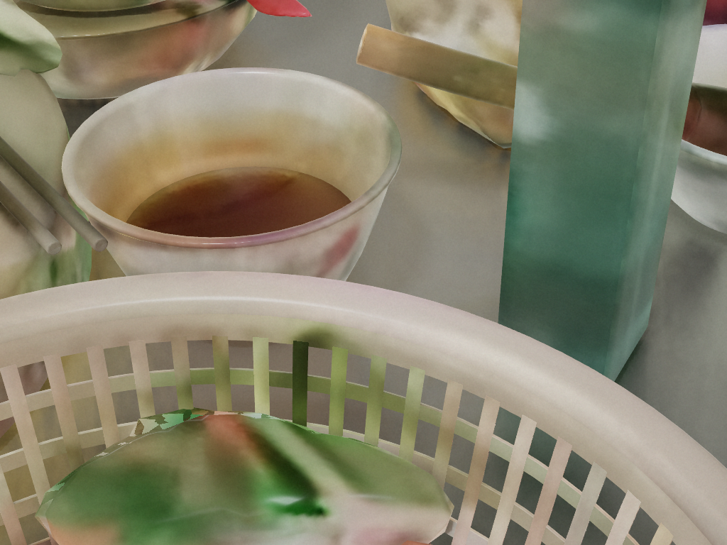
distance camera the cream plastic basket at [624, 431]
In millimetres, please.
Approximately 297 millimetres

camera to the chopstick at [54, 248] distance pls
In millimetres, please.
Approximately 425 millimetres

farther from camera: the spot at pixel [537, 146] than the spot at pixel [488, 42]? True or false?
False

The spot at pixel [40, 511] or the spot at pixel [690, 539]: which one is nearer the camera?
The spot at pixel [690, 539]

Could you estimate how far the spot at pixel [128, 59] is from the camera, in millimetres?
Approximately 617 millimetres

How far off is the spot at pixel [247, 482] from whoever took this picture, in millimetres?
Approximately 338 millimetres

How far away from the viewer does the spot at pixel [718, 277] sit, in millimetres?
Approximately 516 millimetres

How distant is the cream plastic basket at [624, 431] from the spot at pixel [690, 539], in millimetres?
Approximately 32 millimetres

